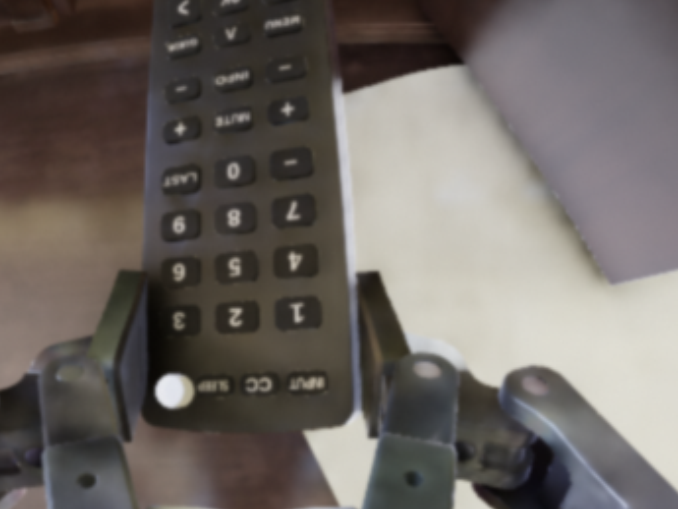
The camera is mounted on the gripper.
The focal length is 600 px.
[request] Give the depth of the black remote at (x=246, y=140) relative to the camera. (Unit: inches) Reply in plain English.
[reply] The range from the camera to the black remote at (x=246, y=140) is 5.3 inches.
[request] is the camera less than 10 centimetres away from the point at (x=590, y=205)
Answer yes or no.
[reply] No.
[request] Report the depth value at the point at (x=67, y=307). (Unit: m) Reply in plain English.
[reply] The point at (x=67, y=307) lies at roughly 0.211 metres from the camera.
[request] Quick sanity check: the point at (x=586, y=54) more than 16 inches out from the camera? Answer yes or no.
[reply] No.
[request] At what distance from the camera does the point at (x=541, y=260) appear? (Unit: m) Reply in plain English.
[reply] From where the picture was taken, the point at (x=541, y=260) is about 0.241 metres away.
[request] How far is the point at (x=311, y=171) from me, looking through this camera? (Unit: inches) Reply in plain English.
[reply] The z-distance from the camera to the point at (x=311, y=171) is 5.1 inches.
